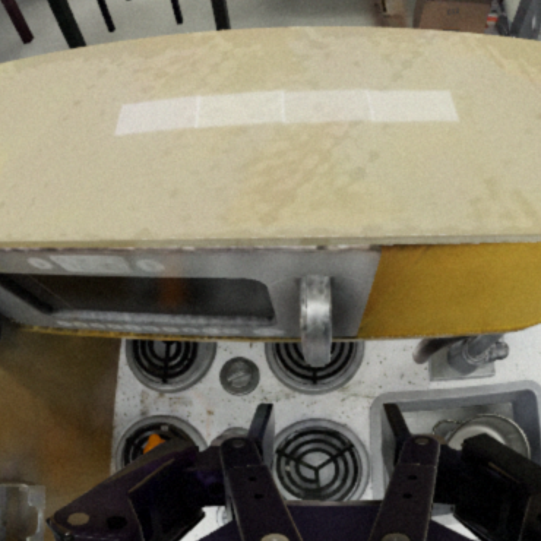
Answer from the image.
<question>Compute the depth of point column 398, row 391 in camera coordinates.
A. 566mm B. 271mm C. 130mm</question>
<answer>A</answer>
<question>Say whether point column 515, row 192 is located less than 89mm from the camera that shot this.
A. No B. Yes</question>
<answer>A</answer>
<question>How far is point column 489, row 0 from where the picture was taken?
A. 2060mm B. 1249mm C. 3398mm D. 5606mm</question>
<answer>B</answer>
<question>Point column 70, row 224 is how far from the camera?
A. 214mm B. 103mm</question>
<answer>A</answer>
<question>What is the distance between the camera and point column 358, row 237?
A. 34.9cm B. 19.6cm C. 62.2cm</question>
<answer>B</answer>
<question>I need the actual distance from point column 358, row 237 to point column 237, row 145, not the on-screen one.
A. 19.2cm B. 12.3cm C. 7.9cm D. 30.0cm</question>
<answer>C</answer>
